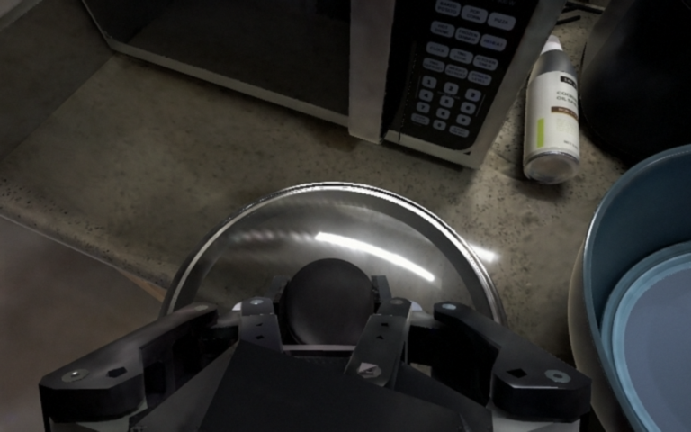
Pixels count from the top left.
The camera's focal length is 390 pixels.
1. Find the depth of the can near (555, 104). Use mm.
I'd say 418 mm.
2. Let me know the depth of pixel (421, 427). Use mm.
Looks like 58 mm.
3. Range to the black air fryer near (598, 40) in mm?
469 mm or so.
4. How far back from the lens is pixel (154, 43) in mm?
Roughly 442 mm.
5. how far apart the can near (555, 104) and the black air fryer near (598, 40)
Use mm.
Approximately 131 mm.
6. In the actual world, pixel (558, 230) is how far from pixel (208, 114) in mm?
It comes to 415 mm.
7. Which object has the greater depth, pixel (208, 114) or pixel (558, 230)?
I'd go with pixel (208, 114).
8. Measure the straight-line distance from pixel (254, 207) to pixel (231, 84). Use mm.
roughly 258 mm
